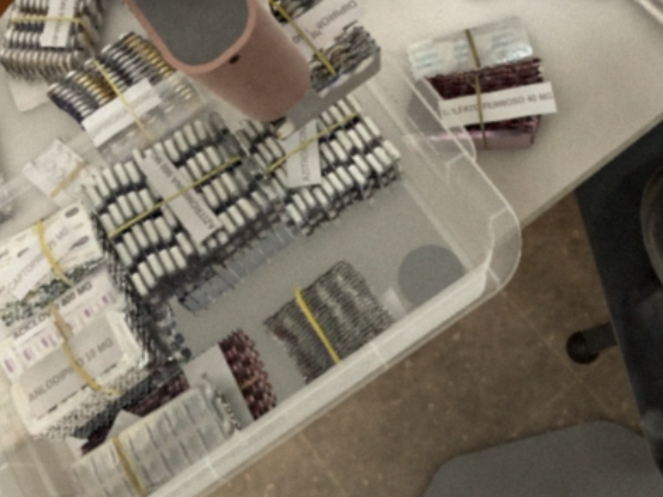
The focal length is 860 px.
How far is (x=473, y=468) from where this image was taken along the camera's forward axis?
134.9 cm

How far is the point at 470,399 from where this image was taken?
1.394 meters

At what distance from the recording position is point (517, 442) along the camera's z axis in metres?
1.349

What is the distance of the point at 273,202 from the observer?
618mm

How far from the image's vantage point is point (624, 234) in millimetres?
990

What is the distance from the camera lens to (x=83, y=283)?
24.73 inches

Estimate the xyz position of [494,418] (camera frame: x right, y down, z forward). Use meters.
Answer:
(0.257, 0.266, 1.381)

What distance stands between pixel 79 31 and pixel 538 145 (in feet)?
1.324

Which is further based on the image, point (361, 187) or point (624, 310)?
point (624, 310)

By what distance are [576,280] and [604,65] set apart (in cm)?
77.1

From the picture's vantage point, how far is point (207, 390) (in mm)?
598

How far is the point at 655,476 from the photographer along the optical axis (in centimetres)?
130.9

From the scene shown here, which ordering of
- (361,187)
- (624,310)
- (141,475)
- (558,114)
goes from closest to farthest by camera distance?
(141,475) → (361,187) → (558,114) → (624,310)

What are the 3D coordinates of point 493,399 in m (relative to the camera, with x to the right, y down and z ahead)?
(0.256, 0.237, 1.389)

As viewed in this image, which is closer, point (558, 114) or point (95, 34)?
point (558, 114)

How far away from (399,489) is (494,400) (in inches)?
8.02

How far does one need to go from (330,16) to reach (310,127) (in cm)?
13.0

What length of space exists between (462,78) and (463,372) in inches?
32.01

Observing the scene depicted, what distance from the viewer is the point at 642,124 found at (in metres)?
0.680

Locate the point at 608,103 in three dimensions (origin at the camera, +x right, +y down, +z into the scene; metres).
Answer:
(0.223, -0.117, 0.688)

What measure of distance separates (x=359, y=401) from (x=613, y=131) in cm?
83.0

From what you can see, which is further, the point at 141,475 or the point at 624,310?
the point at 624,310

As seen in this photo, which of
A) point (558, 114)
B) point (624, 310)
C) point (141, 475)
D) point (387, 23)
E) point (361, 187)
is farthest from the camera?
point (624, 310)
